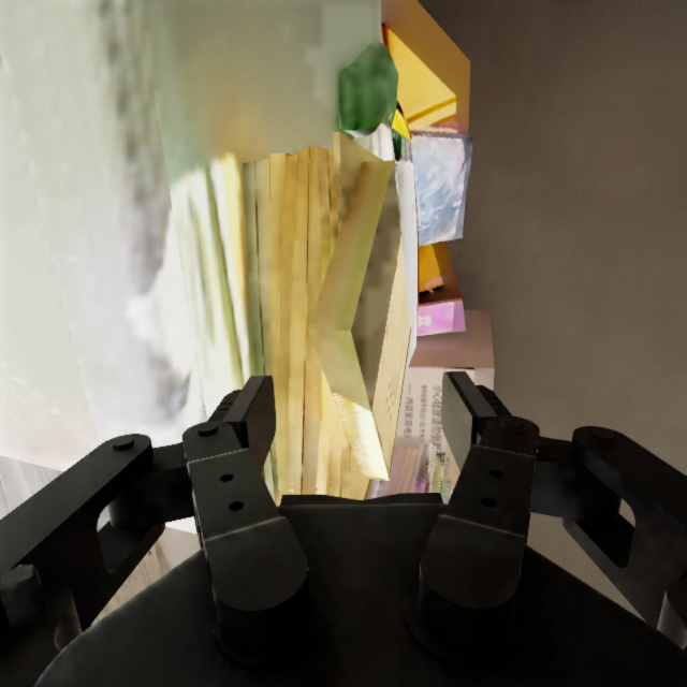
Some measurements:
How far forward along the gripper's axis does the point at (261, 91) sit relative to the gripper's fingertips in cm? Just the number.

14.5

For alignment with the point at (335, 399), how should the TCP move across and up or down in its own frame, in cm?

left: 1.1; down: 3.3

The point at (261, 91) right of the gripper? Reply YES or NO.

NO

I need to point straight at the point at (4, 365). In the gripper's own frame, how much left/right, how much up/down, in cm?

left: 23.8; down: 4.0

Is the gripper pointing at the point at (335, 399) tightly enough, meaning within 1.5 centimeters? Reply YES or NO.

NO

